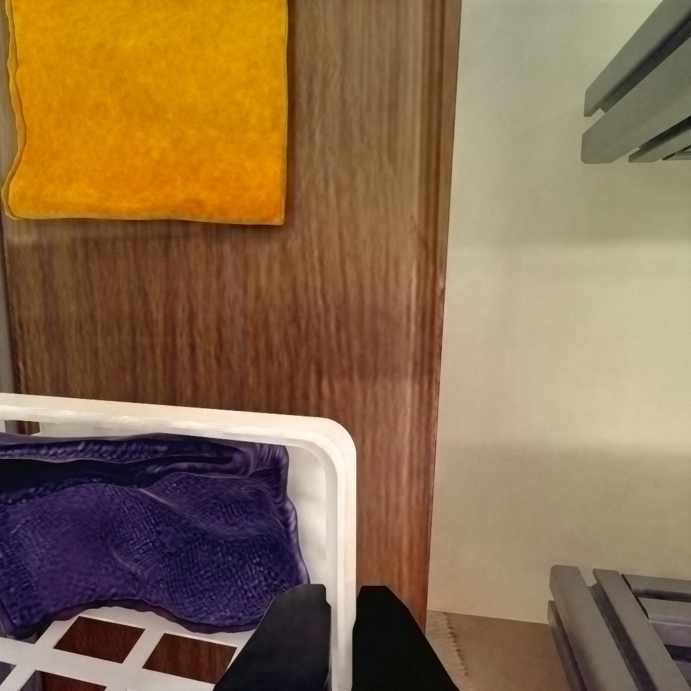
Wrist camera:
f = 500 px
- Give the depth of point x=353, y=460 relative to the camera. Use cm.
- ~9.1 centimeters
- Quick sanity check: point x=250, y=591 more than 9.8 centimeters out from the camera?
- Yes
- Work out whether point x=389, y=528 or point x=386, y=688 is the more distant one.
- Point x=389, y=528
